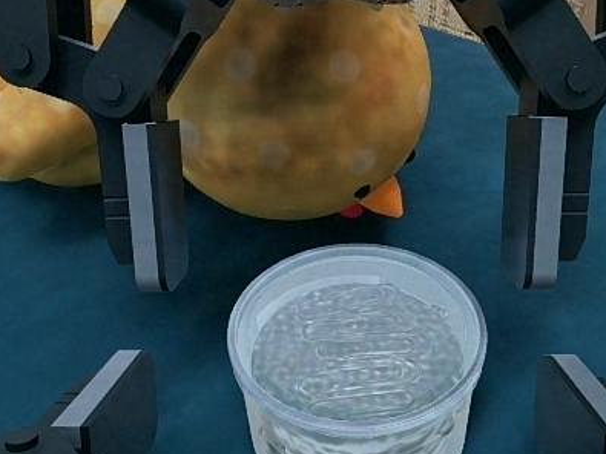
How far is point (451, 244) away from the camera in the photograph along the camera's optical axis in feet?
0.760

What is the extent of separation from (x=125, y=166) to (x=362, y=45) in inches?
3.23

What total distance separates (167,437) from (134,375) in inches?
1.86

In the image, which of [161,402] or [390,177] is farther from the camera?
[390,177]

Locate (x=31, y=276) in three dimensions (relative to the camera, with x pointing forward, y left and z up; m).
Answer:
(0.232, 0.096, -0.018)

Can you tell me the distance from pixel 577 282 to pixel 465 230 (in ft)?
0.143

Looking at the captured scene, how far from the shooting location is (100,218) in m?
0.259

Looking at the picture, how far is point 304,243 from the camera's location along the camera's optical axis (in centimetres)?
23.8

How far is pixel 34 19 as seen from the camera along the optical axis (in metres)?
0.131

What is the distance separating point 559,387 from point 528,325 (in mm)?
73

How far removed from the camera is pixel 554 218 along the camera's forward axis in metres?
0.135

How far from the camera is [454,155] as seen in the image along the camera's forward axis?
28.1 centimetres

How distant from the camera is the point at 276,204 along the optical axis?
209 millimetres

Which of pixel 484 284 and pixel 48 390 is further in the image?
pixel 484 284

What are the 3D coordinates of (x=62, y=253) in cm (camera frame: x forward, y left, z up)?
(24.1, 8.9, -1.0)

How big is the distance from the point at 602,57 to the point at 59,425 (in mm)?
121

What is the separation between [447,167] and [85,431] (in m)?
0.199

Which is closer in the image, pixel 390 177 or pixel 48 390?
pixel 48 390

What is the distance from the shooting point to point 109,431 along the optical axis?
0.119 meters

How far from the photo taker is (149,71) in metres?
0.132

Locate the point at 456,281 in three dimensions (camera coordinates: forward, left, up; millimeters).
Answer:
(161, -38, -14)
